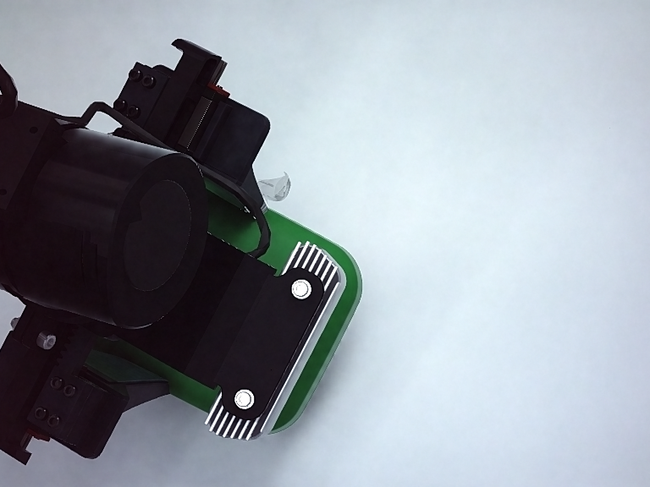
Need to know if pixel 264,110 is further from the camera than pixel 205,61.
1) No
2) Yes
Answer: 2
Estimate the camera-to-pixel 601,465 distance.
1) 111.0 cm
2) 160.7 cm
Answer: 1
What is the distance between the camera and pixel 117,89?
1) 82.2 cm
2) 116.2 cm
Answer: 2
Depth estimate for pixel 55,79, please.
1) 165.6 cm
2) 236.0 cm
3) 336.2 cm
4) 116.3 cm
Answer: 4
